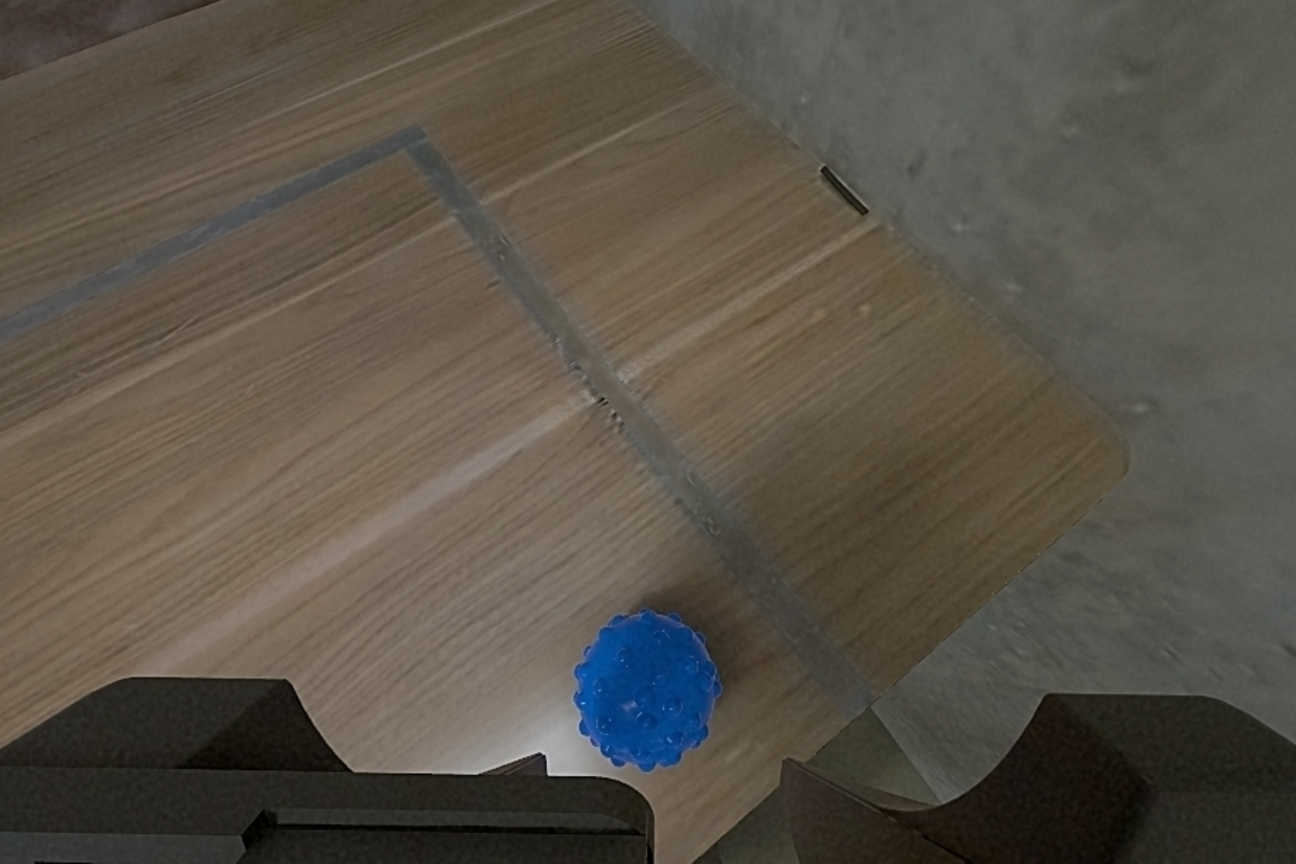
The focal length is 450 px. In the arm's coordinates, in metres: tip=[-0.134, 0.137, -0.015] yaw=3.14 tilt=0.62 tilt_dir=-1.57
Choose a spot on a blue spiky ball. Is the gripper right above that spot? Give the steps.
Blue spiky ball: pixel (625, 684)
Where the gripper would land: (664, 744)
Offset right in the picture ≈ -0.015 m
Offset up in the picture ≈ 0.021 m
Picture right, in the arm's axes = (cos(yaw), sin(yaw)) = (cos(3.14), sin(3.14)) = (-1.000, 0.002)
Picture up, in the arm's axes = (-sin(yaw), cos(yaw)) = (-0.002, -1.000)
Move = offset right * picture right + offset up * picture up = -0.015 * (-1.000, 0.002) + 0.021 * (-0.002, -1.000) = (0.015, -0.021) m
Goal = tip + move = (-0.134, 0.137) + (0.015, -0.021) = (-0.119, 0.116) m
Length of the move = sqrt(0.015^2 + (-0.021)^2) = 0.026 m
Lined up (within 0.02 m)? 0.026 >= 0.02, so no
